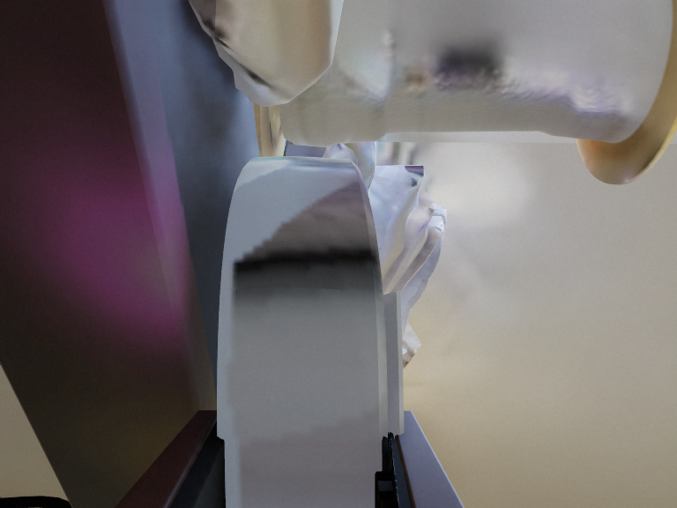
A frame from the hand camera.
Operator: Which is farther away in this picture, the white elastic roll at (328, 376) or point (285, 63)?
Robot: point (285, 63)
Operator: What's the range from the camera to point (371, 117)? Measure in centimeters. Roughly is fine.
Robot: 24 cm
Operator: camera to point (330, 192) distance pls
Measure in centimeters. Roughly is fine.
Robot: 11 cm
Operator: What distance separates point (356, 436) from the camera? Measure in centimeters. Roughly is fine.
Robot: 9 cm
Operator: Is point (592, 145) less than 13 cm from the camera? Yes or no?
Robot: no
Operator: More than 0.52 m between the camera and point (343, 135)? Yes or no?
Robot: no
